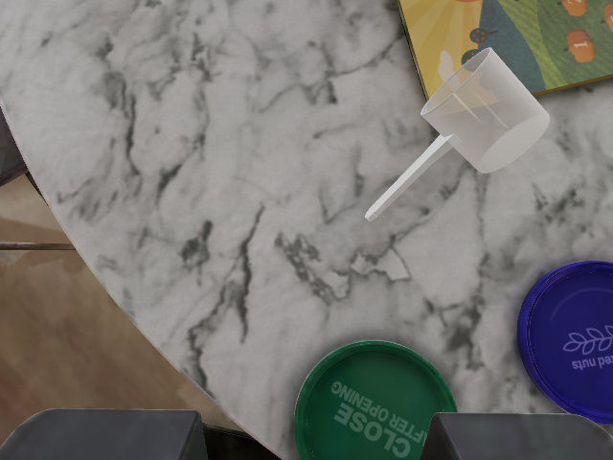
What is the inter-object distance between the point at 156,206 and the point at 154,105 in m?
0.064

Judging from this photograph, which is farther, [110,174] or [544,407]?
[110,174]

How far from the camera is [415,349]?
232 mm

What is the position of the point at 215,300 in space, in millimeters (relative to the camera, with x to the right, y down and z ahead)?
(-52, 40, 239)

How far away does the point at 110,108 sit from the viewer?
259 millimetres

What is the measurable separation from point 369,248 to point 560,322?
0.366 feet

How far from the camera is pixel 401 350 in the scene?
8.78 inches

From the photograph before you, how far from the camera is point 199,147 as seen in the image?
0.254 metres

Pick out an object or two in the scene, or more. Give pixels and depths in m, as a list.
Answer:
- white scoop [496, 114]: 0.204 m

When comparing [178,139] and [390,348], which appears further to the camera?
[178,139]

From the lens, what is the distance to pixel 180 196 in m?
0.249

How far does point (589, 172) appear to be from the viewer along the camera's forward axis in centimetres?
24.7

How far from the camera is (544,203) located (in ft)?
0.803

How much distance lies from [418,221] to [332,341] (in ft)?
0.278

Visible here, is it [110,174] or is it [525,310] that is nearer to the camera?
[525,310]

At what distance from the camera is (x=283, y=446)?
22.5 cm

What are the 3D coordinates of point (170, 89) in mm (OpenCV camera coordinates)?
(-85, -88, 261)

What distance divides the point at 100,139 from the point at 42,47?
75mm
